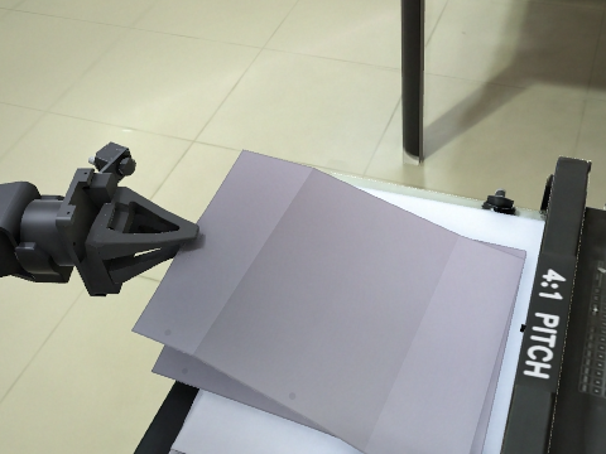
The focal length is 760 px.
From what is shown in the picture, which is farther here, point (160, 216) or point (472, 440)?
point (160, 216)

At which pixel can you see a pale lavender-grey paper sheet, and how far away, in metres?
(331, 262), 0.636 metres

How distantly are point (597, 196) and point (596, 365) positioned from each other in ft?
4.591

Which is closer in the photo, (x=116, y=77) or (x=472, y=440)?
(x=472, y=440)

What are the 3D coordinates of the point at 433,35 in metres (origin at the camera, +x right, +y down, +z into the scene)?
(0.420, -0.616, 2.452)

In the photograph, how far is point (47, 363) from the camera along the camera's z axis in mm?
1624

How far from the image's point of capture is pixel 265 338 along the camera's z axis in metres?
0.584

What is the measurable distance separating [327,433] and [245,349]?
0.089m

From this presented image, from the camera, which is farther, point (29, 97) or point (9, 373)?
point (29, 97)

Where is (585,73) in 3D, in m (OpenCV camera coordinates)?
(0.831, -0.452, 2.255)

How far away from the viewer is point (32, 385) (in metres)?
1.587

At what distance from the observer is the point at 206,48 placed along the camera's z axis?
248.3 cm

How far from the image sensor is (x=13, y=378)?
1601 millimetres

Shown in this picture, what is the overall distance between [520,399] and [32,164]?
1.845 m

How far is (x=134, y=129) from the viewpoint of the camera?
2.197m

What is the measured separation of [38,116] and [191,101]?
0.463 meters

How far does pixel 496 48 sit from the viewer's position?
2.378 m

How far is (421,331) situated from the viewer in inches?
24.20
